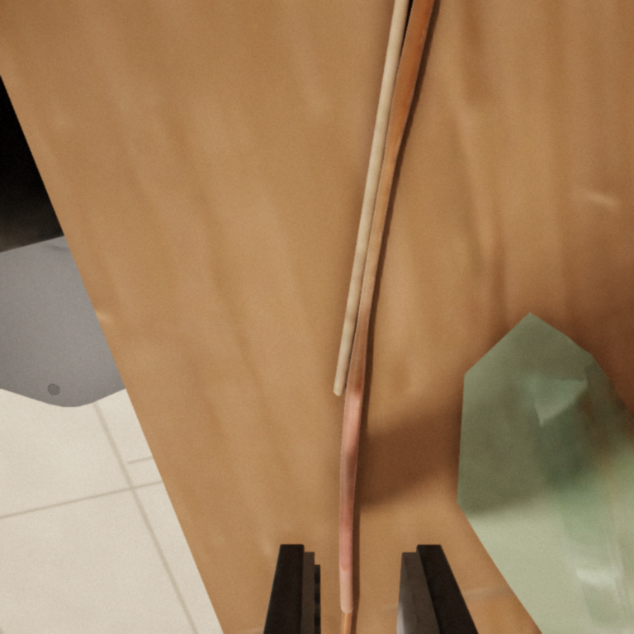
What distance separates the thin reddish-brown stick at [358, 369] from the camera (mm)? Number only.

98

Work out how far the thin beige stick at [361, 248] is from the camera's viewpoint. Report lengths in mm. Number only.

91

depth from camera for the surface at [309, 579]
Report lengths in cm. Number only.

8

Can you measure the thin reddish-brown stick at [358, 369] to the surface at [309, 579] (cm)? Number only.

4

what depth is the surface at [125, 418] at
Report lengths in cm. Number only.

95

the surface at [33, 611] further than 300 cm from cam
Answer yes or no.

No

